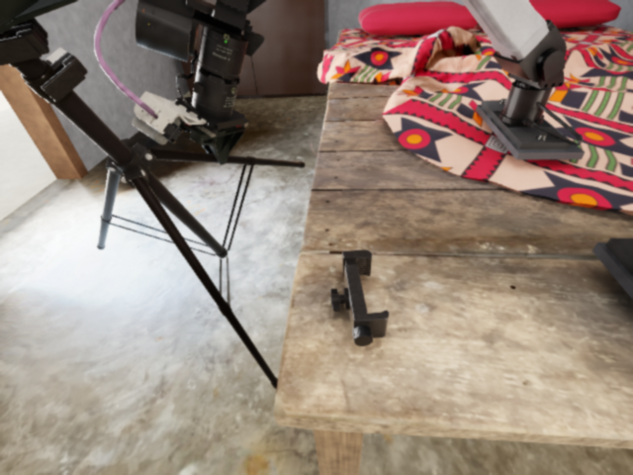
Where along the depth axis is the black tripod located at <25, 48>, counting from the camera? Tell me briefly.
Answer: From the lens, the black tripod located at <25, 48> is about 23.9 cm away.
how about the black phone clamp located at <355, 307>, is it farther than 10 cm from the camera
Answer yes or no.
Answer: Yes
In this photo, does the spot at <449, 362> lie less than 60 cm from the point the shot was taken from? Answer yes or no.
Answer: Yes
